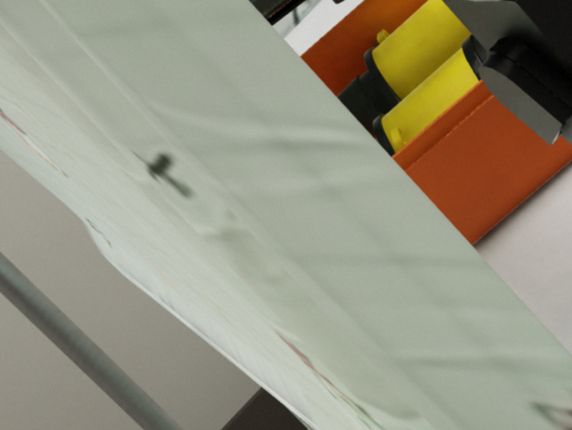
Operator: Camera-wise, pixel (361, 82) or pixel (93, 322), which is closer?
Robot: Pixel (361, 82) is nearer.
Operator: Please determine how far apart pixel (124, 333) and pixel (179, 326) are. Answer in meters.
Robot: 0.07 metres or so.
Operator: In this image, is pixel (166, 417) over 3 metres away from the camera? (Y/N)
Robot: N
